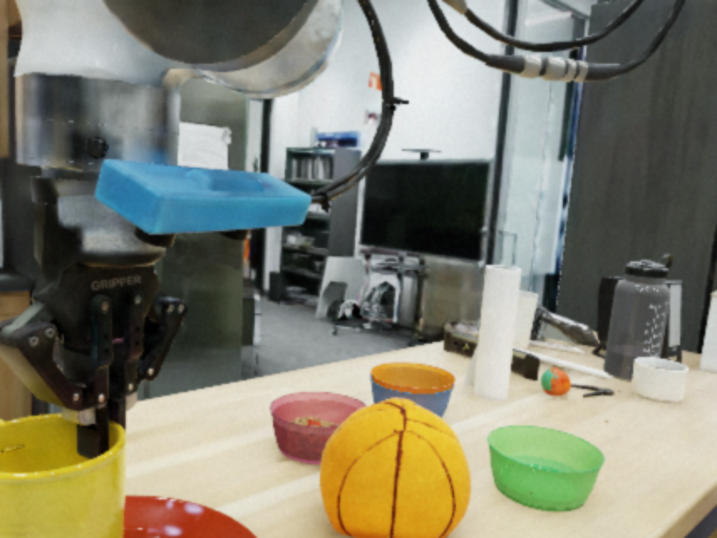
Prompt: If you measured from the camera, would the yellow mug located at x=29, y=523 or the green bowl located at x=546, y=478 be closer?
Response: The yellow mug

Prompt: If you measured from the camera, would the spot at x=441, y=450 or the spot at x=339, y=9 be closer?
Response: The spot at x=339, y=9

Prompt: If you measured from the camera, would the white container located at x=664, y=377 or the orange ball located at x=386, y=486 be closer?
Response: The orange ball

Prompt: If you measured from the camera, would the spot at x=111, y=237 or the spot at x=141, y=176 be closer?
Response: The spot at x=141, y=176

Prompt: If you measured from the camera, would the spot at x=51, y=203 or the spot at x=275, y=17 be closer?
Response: The spot at x=275, y=17

